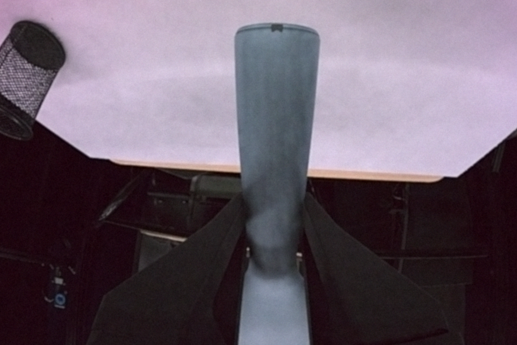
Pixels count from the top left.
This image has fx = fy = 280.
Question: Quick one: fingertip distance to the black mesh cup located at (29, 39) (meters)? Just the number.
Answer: 0.322

